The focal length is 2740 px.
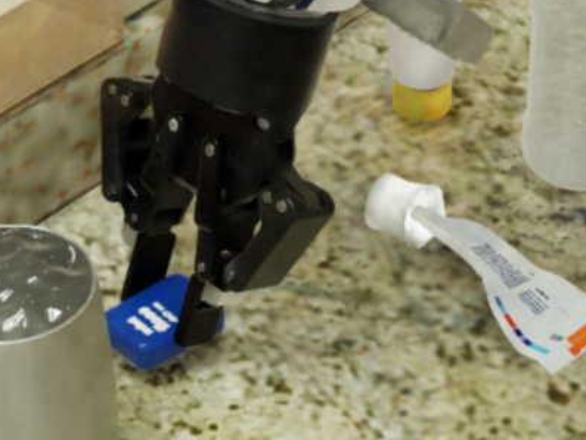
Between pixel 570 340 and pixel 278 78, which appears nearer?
pixel 278 78

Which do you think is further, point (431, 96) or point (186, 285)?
point (431, 96)

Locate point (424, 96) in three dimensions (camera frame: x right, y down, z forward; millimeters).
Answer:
(69, -64, 1432)

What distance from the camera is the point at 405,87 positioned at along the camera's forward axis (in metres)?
1.433

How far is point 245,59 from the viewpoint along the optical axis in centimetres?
120.6

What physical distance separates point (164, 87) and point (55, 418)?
6.99 inches

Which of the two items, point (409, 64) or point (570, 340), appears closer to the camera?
point (570, 340)

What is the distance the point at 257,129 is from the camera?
1228 mm

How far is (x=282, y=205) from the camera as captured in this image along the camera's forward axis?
1217mm

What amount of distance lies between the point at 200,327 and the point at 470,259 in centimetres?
13.6

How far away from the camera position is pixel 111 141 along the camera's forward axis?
1.291 m

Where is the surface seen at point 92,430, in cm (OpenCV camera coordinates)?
(-8.8, 9.2, 119.5)

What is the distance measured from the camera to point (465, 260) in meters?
1.326

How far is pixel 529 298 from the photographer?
1.321 meters

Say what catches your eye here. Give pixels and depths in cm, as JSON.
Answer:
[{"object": "white toothpaste tube", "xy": [532, 316], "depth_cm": 131.4}]

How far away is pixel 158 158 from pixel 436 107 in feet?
0.732

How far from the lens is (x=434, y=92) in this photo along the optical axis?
143.1 centimetres

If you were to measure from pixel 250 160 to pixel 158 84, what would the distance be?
67mm
